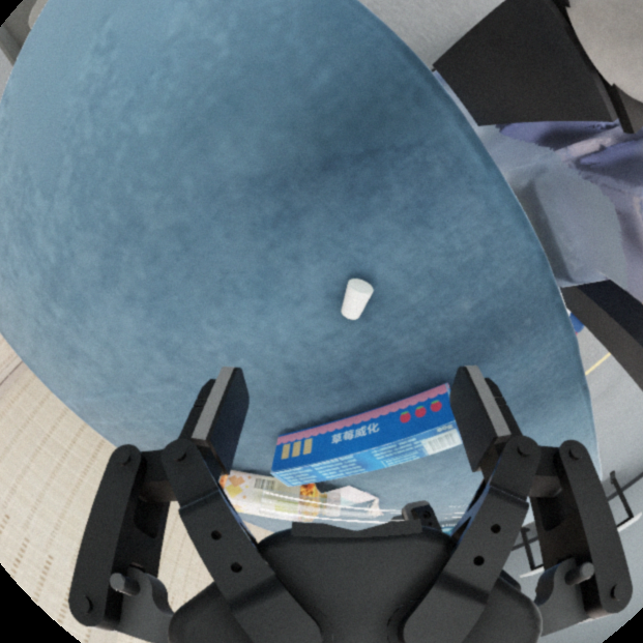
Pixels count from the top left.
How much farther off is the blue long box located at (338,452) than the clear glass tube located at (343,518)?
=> 4.0 in
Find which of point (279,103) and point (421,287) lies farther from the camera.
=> point (421,287)
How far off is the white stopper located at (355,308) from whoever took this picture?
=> 8.8 in
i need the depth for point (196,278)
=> 9.5 in
